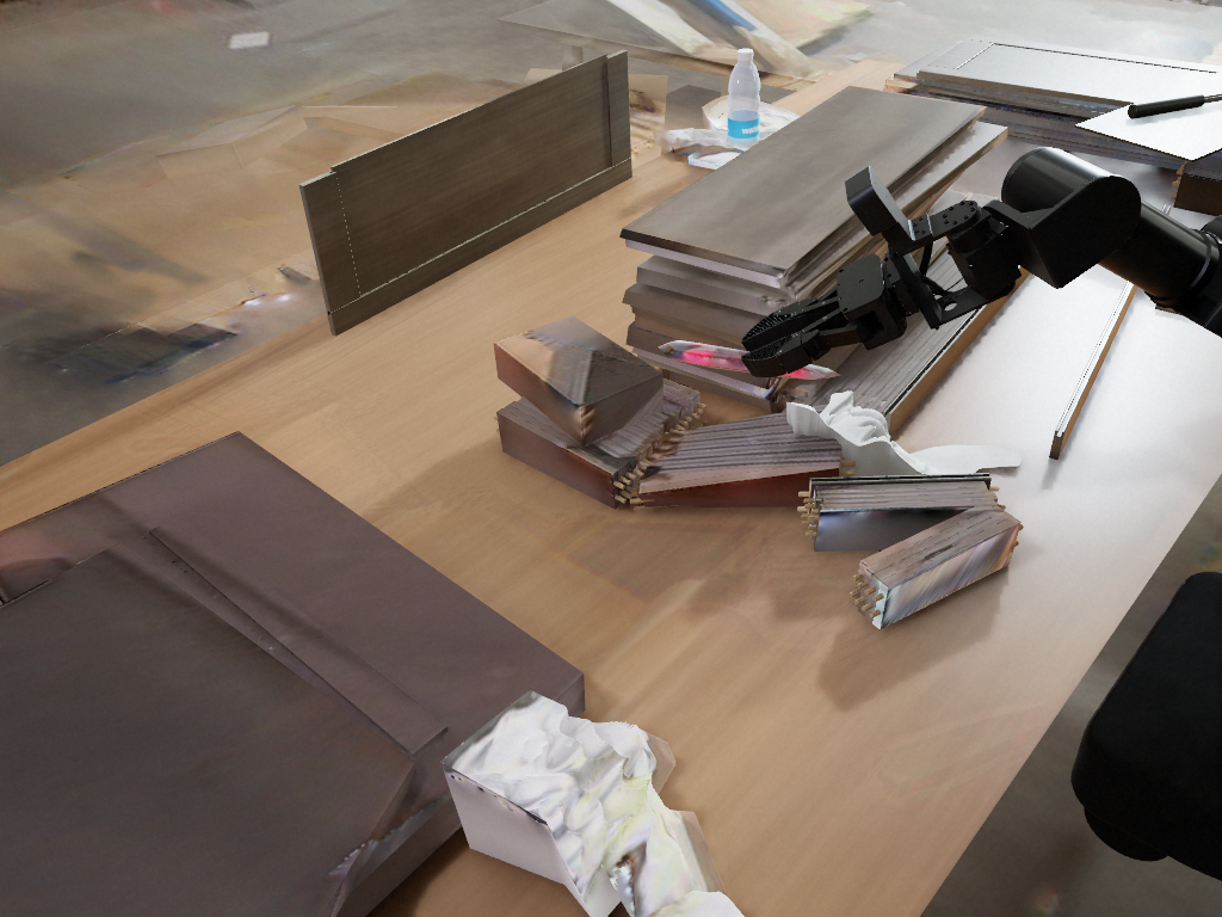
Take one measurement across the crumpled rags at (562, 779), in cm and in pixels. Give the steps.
Physical size ≈ 19.2 cm
Edge pixels: (528, 691), (613, 908)
Size in the image = √((613 - 528)² + (908 - 691)²) = 233 px
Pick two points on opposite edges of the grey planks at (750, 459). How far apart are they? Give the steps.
Physical size ≈ 23.5 cm
Edge pixels: (650, 461), (844, 458)
Size in the image = √((844 - 650)² + (461 - 458)²) = 194 px
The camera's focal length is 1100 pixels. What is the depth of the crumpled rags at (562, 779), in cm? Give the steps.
Depth = focal length · physical size / size in the image = 1100 · 19.2 / 233 = 90.6 cm
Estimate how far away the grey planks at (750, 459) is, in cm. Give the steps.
Depth = focal length · physical size / size in the image = 1100 · 23.5 / 194 = 133.2 cm
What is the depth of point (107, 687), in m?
1.062
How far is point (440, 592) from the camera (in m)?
1.166
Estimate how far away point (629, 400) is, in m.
1.364
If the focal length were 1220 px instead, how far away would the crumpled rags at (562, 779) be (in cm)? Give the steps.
Depth = focal length · physical size / size in the image = 1220 · 19.2 / 233 = 100.5 cm
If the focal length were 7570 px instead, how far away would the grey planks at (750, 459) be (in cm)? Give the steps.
Depth = focal length · physical size / size in the image = 7570 · 23.5 / 194 = 917.0 cm
